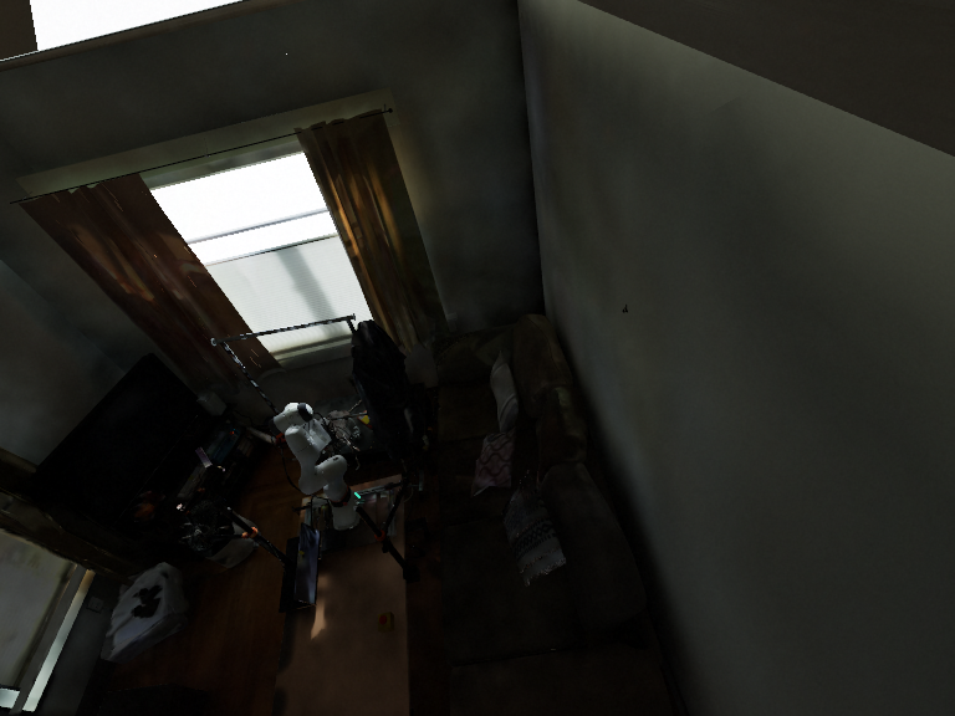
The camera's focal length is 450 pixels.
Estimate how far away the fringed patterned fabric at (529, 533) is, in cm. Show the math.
Real size ≈ 46.2 cm
Edges: (513, 491), (546, 574)
Size in the image = √((546 - 513)² + (574 - 491)²) = 89 px
Distance = focal length · real size / size in the image = 450 · 46.2 / 89 = 233.6 cm
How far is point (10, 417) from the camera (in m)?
2.633
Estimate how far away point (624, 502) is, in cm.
248.5
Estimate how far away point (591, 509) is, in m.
2.189
